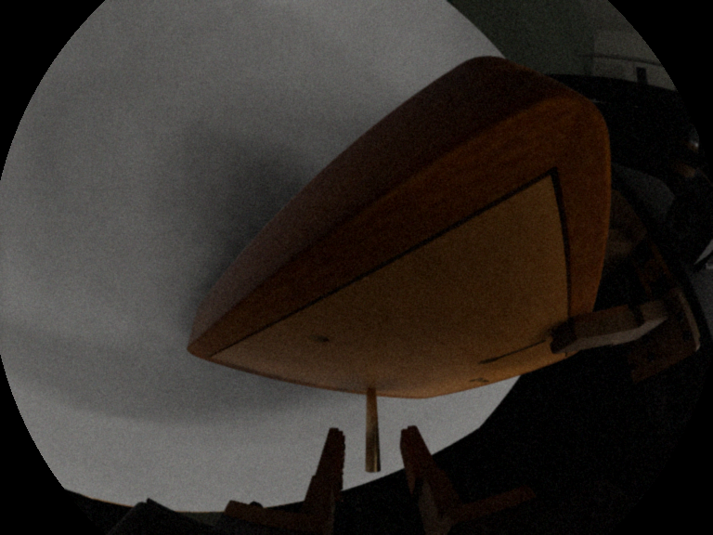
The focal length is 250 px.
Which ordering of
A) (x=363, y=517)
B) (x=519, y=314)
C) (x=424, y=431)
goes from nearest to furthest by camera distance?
1. (x=519, y=314)
2. (x=424, y=431)
3. (x=363, y=517)

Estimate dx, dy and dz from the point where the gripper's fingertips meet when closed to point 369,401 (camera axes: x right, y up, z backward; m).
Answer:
(-0.001, 0.017, -0.009)

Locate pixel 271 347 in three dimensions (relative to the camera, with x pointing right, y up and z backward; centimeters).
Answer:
(-2.2, -2.1, -6.2)

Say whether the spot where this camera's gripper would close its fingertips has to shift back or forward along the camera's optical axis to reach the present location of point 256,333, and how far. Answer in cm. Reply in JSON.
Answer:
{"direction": "back", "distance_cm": 4.7}

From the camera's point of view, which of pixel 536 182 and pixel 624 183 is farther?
pixel 624 183

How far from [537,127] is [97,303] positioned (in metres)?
0.136

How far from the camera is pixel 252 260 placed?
4.7cm

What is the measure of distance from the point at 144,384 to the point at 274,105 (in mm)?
141

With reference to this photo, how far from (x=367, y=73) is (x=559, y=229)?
0.092 metres

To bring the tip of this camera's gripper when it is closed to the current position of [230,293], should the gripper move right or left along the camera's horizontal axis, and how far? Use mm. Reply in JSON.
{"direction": "left", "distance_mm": 35}

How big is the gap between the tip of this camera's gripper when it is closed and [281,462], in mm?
128

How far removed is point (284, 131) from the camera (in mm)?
78

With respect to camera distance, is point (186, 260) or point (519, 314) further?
point (186, 260)

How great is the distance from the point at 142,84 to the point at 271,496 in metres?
0.361

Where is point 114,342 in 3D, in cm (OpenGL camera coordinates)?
(-11.0, -3.4, -7.4)

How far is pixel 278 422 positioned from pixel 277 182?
5.68 inches

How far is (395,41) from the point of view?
0.076 m

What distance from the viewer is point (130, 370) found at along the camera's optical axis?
0.081 m

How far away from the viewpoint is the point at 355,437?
19.1cm

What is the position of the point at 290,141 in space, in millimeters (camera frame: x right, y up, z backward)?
(-24, 45, -80)

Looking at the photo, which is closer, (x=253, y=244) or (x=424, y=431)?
(x=253, y=244)

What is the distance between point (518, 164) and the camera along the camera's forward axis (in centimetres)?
2.0

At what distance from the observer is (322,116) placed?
81mm

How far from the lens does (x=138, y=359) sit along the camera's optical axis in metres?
0.082

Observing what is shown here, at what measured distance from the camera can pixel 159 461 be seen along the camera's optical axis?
10.9 cm

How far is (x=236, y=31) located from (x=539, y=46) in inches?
71.10

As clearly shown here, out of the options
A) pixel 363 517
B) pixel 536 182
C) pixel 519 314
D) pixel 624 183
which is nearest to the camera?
pixel 536 182
